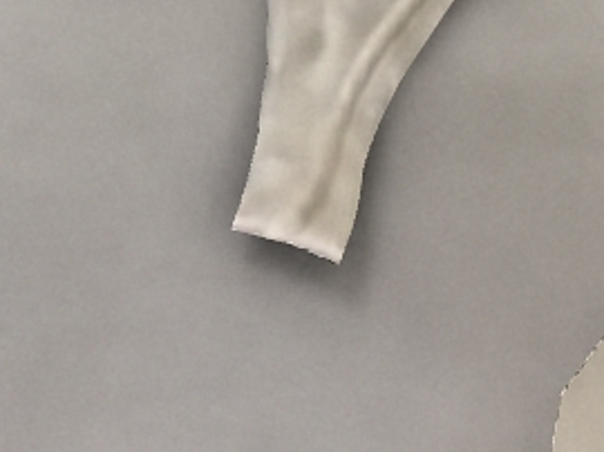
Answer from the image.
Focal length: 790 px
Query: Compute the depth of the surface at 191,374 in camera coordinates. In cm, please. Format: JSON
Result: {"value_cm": 16.9}
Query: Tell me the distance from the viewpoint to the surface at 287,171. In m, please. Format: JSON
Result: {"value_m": 0.172}
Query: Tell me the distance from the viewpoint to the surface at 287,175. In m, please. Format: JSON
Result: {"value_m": 0.171}
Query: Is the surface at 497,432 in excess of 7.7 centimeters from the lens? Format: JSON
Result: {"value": true}
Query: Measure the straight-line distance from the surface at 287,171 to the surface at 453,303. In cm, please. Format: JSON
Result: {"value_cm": 5.1}
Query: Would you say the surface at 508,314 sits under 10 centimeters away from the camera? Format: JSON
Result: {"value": false}
